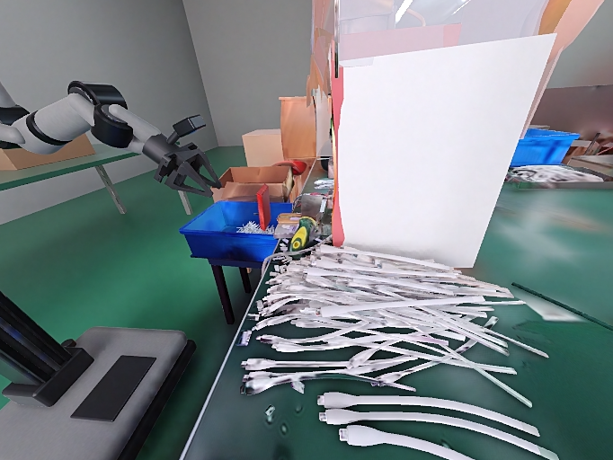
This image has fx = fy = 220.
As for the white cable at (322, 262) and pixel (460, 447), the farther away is the white cable at (322, 262).
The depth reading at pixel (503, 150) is 27.8 centimeters.
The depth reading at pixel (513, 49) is 23.3 centimeters.
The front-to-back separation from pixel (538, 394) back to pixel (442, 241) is 14.4 centimeters.
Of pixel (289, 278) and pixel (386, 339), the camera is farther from pixel (289, 278).
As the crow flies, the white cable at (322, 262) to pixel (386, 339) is 12.1 centimeters.
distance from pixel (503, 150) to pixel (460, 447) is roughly 32.9 centimeters
